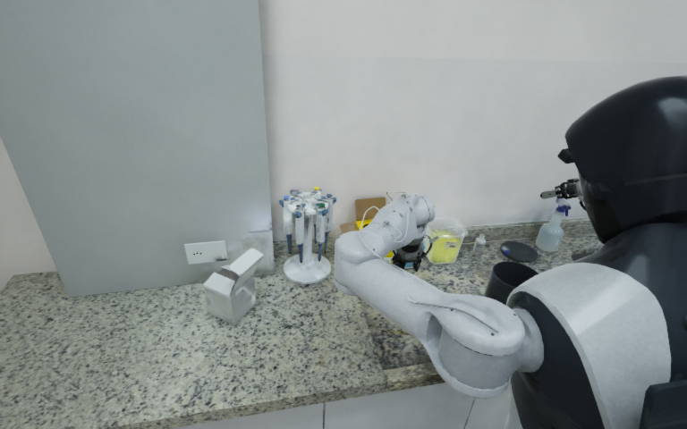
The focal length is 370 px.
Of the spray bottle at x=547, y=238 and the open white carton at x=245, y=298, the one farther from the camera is the spray bottle.
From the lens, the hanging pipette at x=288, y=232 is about 120 cm away.
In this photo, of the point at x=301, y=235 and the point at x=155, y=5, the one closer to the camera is the point at x=155, y=5.
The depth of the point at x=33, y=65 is 83 cm.
